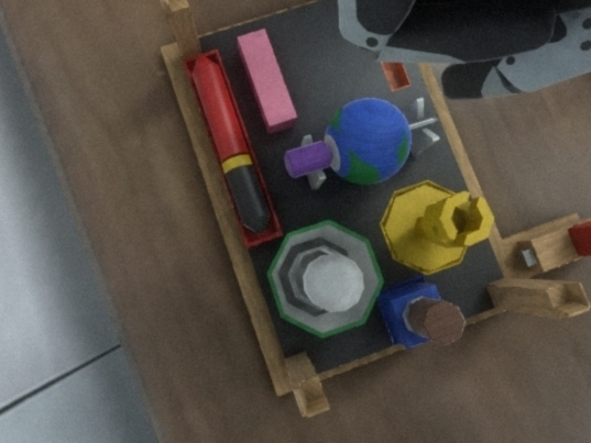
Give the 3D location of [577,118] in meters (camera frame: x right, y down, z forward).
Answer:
(0.193, -0.071, 0.280)

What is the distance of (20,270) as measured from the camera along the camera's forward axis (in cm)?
27.7

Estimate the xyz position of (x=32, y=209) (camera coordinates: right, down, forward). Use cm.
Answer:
(-22.5, -1.0, 32.1)

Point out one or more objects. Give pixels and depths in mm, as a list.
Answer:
- pen [230, 135]: 220 mm
- inkwell [398, 320]: 218 mm
- brown cylinder [436, 321]: 194 mm
- black cylinder [244, 189]: 218 mm
- globe [360, 125]: 201 mm
- white knob [331, 281]: 189 mm

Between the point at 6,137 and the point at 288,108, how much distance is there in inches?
10.03

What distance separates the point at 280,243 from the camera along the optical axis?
0.239 m

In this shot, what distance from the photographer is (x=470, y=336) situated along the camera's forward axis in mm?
256

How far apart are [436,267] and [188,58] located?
0.653ft

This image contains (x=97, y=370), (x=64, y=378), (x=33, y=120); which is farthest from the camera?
(x=33, y=120)

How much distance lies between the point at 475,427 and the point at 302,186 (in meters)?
0.185

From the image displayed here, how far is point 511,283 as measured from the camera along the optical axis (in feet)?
0.756

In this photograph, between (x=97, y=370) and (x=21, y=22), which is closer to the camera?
(x=21, y=22)

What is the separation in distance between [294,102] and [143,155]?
0.342ft

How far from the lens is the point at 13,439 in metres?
0.216

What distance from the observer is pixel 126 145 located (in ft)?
0.822

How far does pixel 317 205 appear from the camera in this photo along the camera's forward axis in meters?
0.243

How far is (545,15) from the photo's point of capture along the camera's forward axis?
9.8 cm
